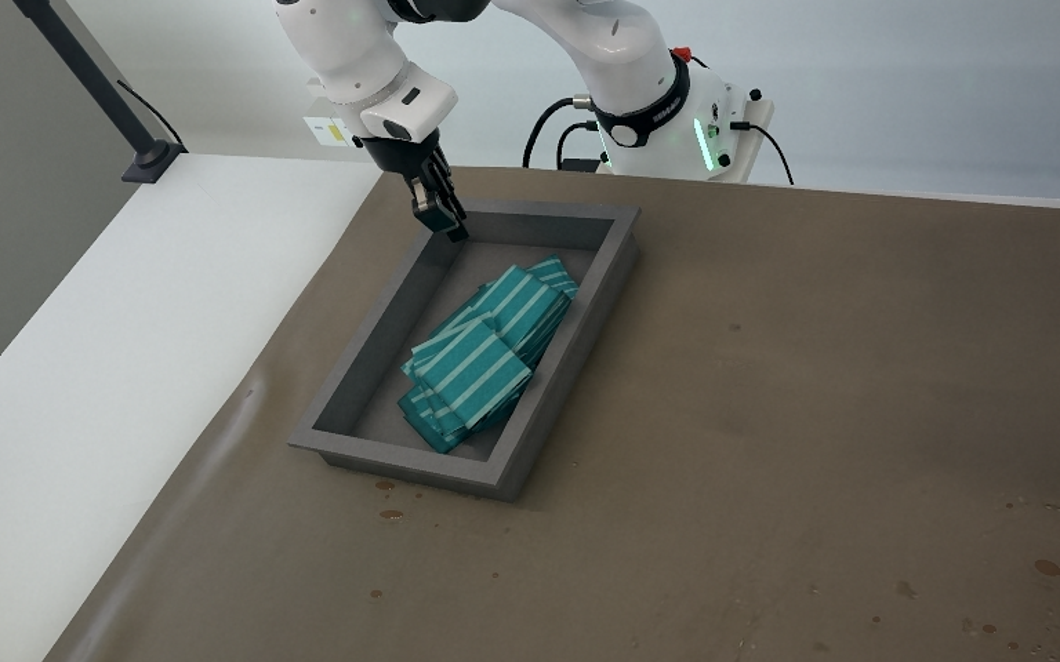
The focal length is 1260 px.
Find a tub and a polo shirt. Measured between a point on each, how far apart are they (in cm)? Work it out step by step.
Tub: at (497, 457), depth ≈ 122.7 cm
Polo shirt: at (471, 342), depth ≈ 129.1 cm
Difference in the image plane ≈ 11.5 cm
Depth difference = 129.1 − 122.7 = 6.4 cm
Straight-line distance = √(difference in the image plane² + depth difference²) = √(11.5² + 6.4²) = 13.2 cm
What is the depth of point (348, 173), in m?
1.765
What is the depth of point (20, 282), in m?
2.996
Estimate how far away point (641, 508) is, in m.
1.198
